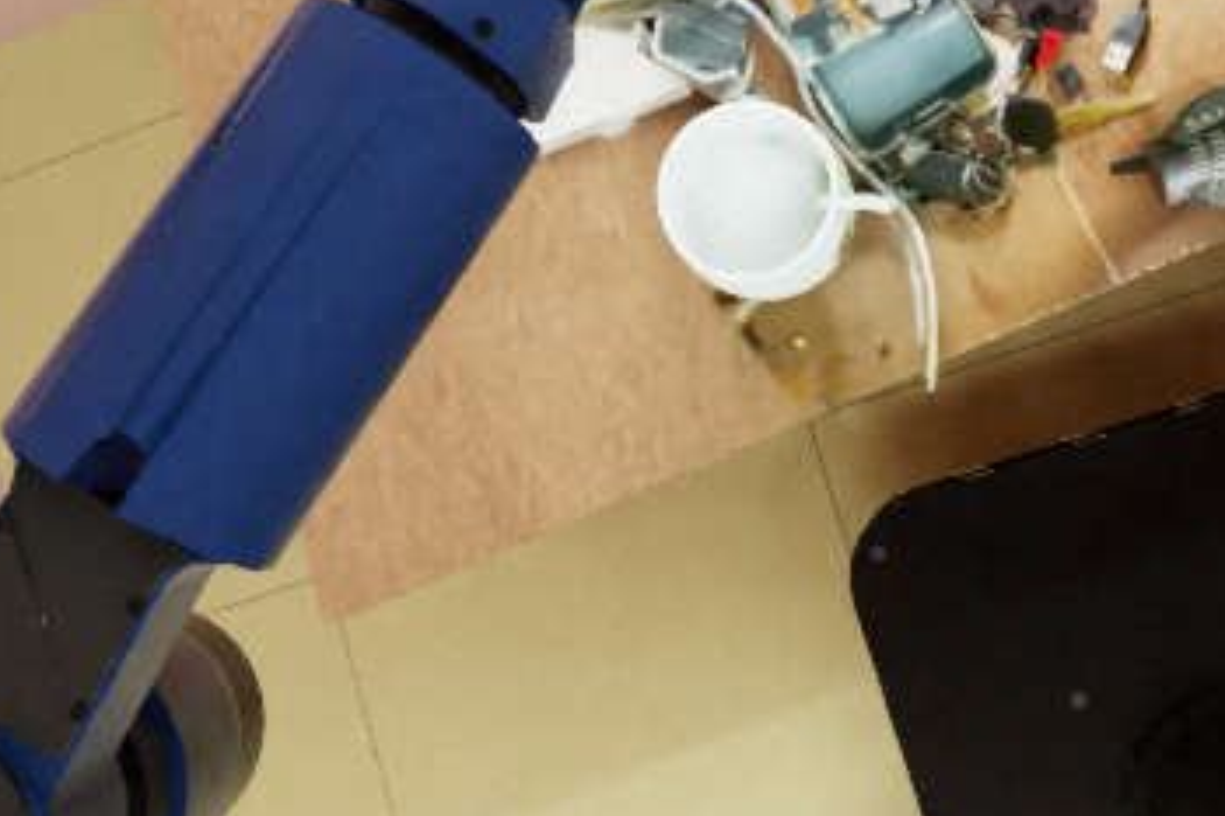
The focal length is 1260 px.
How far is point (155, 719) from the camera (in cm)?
29.3
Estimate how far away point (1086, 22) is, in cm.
53.3
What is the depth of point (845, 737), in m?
1.374
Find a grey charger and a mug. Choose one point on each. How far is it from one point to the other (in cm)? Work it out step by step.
Grey charger: pixel (694, 43), depth ≈ 65.2 cm
Mug: pixel (736, 222), depth ≈ 67.2 cm
Gap across the image ≈ 9.3 cm
Depth gap = 67.2 − 65.2 = 2.0 cm
Total distance = √(gap across the image² + depth gap²) = √(9.3² + 2.0²) = 9.5 cm
